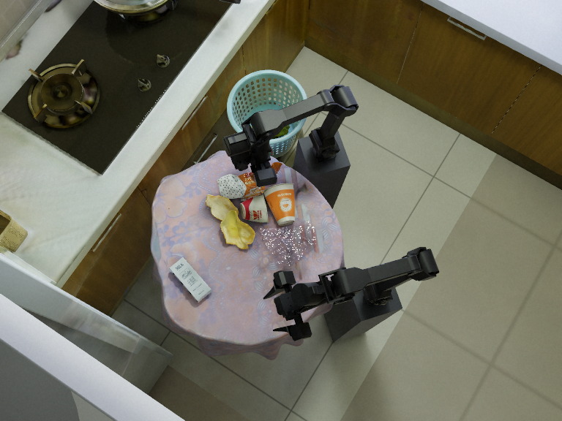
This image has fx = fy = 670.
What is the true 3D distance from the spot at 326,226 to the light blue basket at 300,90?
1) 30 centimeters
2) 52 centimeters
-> 2
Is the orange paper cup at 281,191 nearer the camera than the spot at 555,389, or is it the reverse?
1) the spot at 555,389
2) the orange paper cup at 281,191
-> 2
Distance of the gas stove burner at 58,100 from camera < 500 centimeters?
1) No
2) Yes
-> 2
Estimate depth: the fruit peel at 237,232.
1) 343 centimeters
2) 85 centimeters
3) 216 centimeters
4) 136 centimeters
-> 3
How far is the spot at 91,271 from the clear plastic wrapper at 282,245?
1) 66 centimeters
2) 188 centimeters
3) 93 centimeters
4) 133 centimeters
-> 1
